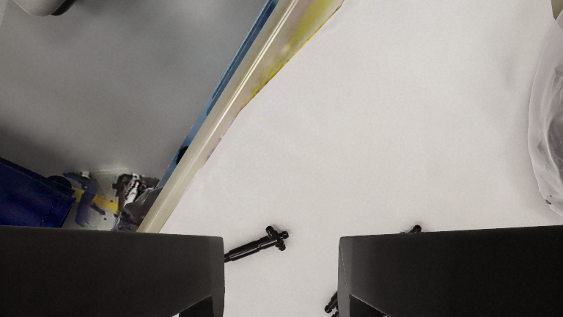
The distance between the lens and the loose black connector at (252,246) is 0.295 m.
The distance between the lens and the spot at pixel (353,244) is 0.070 m.
The distance between the lens and the spot at pixel (74,316) is 0.029 m.
The distance between the lens and the spot at pixel (30,172) is 1.255 m.
